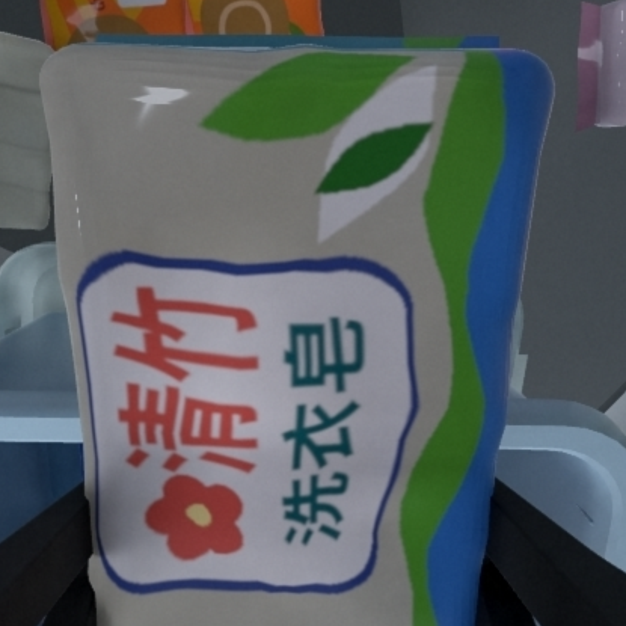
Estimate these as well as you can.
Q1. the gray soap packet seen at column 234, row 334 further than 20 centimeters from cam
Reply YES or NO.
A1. NO.

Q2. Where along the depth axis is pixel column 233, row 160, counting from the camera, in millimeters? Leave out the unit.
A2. 74

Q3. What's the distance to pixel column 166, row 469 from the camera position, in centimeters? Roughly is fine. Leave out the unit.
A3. 9

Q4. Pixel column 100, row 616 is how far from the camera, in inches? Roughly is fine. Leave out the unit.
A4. 4

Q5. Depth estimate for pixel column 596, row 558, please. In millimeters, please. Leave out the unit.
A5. 77

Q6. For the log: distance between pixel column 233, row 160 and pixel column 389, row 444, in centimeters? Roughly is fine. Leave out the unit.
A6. 5

